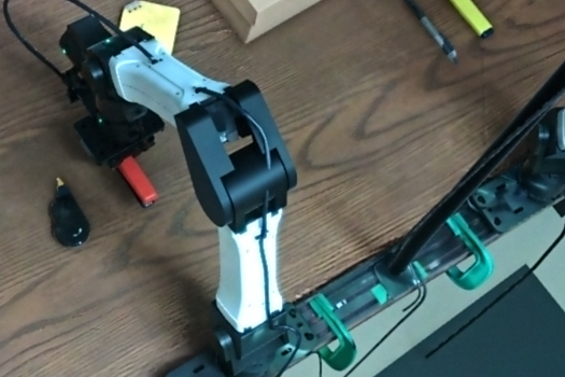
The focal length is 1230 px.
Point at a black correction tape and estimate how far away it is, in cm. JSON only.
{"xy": [68, 210], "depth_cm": 165.5}
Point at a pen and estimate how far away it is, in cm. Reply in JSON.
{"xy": [414, 7], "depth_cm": 184.0}
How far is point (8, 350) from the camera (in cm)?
158.8
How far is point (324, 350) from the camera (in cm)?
169.9
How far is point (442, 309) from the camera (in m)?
2.464
